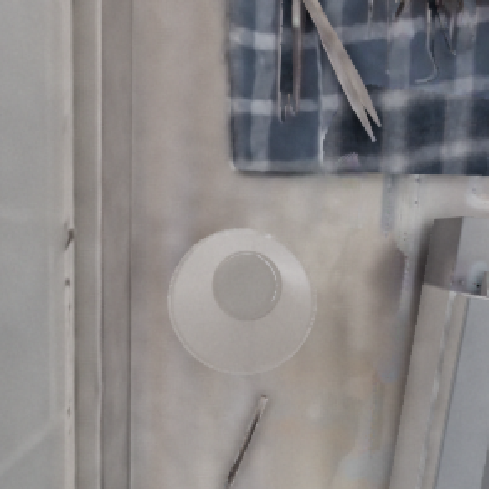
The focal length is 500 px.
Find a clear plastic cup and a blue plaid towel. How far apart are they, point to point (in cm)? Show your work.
Clear plastic cup: at (241, 324), depth ≈ 31.6 cm
Blue plaid towel: at (471, 128), depth ≈ 31.0 cm
Difference in the image plane ≈ 18.7 cm
Depth difference = 31.6 - 31.0 = 0.6 cm
Total distance = √(difference in the image plane² + depth difference²) = √(18.7² + 0.6²) = 18.7 cm
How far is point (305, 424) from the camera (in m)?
0.336
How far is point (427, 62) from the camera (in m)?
0.303
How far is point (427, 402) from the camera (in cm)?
28.5
